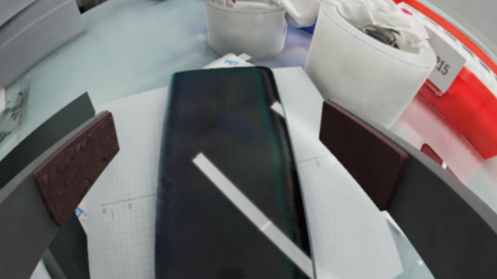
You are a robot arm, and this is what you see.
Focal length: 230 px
- To get my fingers lined up with the spot at pixel (167, 153), which way and how far do I move sideways? Measure in cm.
- left by 2.8 cm
- am I lined up on the spot at pixel (184, 109) to within 4.6 cm
- yep
- Am I, at my fingertips, closer than 28 cm to the spot at pixel (52, 32)?
- nope
